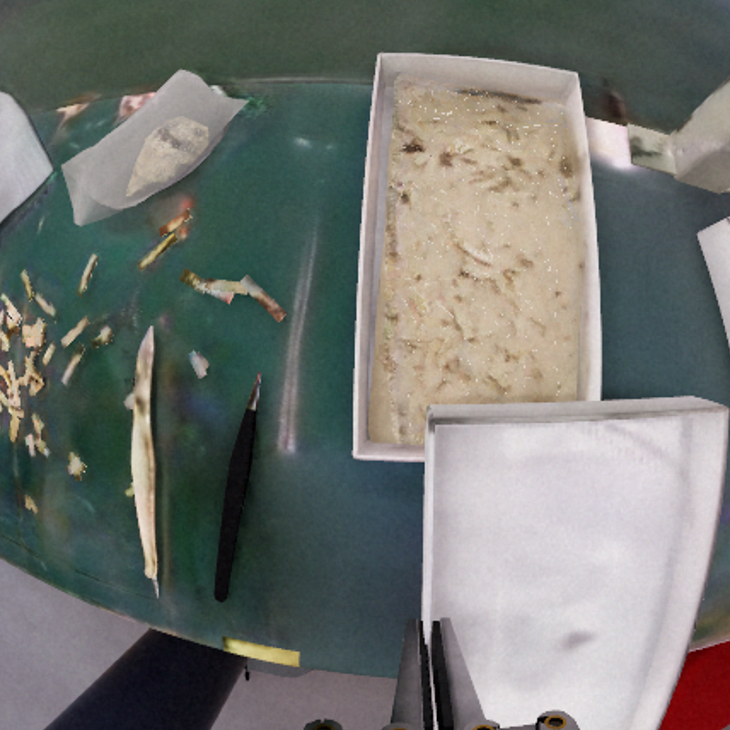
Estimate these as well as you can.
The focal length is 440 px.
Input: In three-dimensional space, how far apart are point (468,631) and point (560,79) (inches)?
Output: 11.2 inches
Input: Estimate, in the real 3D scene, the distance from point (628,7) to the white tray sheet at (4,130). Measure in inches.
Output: 20.2 inches
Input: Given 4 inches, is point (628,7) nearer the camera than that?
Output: no
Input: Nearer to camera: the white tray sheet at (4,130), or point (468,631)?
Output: point (468,631)
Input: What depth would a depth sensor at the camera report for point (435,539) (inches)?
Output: 6.4 inches
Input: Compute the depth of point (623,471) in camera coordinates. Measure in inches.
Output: 6.0 inches
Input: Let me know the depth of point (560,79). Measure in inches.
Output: 7.5 inches
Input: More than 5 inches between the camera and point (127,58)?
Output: yes
